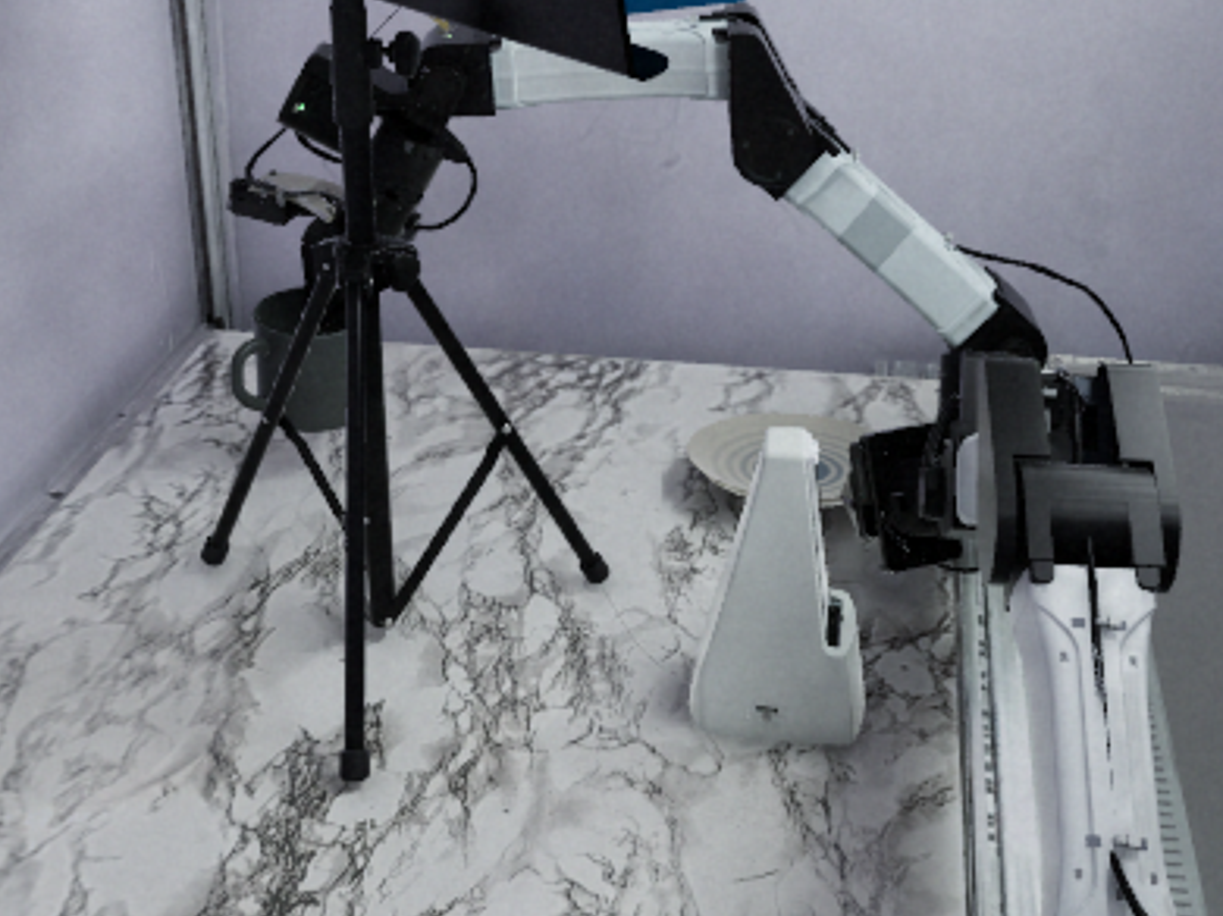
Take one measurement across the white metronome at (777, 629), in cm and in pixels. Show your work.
True span ≈ 20.7 cm
Opposite edges: (777, 427), (777, 740)
Apparent span = 740 − 427 = 313 px
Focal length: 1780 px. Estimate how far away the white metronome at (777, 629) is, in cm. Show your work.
Depth = focal length × true span ÷ apparent span = 1780 × 20.7 ÷ 313 = 117.7 cm
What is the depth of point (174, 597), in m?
1.297
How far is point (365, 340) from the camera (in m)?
1.117
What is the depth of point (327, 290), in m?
1.161
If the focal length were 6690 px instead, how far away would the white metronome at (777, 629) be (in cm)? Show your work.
Depth = focal length × true span ÷ apparent span = 6690 × 20.7 ÷ 313 = 442.4 cm
